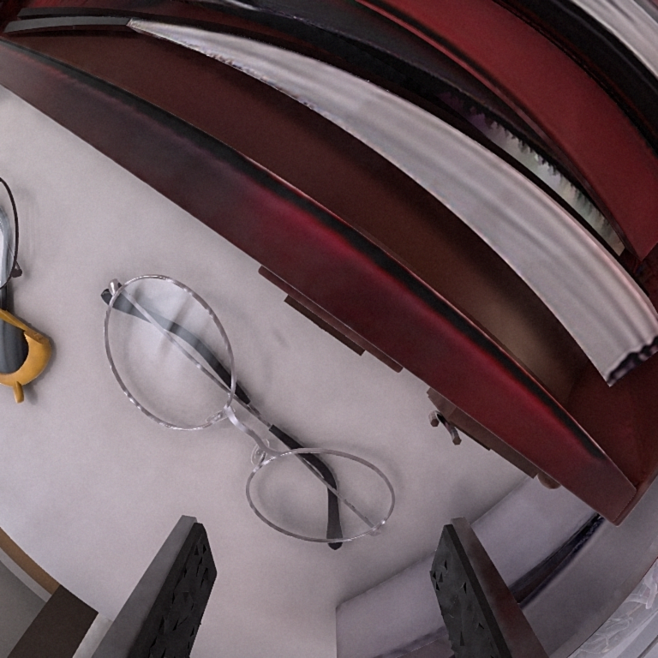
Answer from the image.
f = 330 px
[request] How far are the fingers' ends from the thin white slab near 403,132 in centimetres?
[reply] around 10.5 cm
[request] How far are the fingers' ends from the spot at 223,135 in centimetres?
[reply] around 11.8 cm
[request] How far are the fingers' ends from the spot at 418,410 in centimetres?
[reply] around 5.9 cm
[request] How far are the fingers' ends from the spot at 596,221 in centimetres?
[reply] around 13.1 cm
